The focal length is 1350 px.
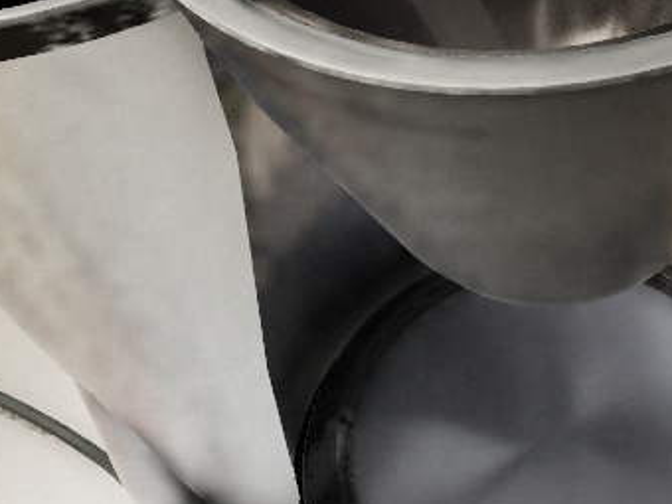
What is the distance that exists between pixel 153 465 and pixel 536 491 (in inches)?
4.71

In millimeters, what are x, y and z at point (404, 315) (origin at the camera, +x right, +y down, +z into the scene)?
(24, 22, 468)

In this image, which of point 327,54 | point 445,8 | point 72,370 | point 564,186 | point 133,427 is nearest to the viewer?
point 327,54

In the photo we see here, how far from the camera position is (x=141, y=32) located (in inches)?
8.83

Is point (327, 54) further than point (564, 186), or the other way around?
point (564, 186)

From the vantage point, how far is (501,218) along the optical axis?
0.24 meters

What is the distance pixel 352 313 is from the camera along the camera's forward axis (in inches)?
18.65

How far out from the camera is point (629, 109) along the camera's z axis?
7.70 inches

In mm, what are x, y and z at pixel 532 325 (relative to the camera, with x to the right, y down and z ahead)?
(67, 25, 460)

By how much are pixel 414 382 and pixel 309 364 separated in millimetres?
36

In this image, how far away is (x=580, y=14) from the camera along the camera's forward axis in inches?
12.42

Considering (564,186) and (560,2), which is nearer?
(564,186)

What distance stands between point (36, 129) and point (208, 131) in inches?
1.20

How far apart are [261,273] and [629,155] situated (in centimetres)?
17.8

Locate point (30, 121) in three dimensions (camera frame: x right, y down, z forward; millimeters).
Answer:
(-52, -22, 237)

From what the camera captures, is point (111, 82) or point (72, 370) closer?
point (111, 82)

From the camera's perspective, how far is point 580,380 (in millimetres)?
444

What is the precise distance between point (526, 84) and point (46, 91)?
86 millimetres

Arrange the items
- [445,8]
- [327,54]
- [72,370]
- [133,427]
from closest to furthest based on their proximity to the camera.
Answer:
[327,54] < [445,8] < [72,370] < [133,427]

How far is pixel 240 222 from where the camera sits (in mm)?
276

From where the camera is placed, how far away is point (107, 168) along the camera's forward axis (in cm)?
25.1

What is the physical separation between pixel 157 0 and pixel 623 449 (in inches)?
10.25

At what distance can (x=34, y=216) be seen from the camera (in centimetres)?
26.4
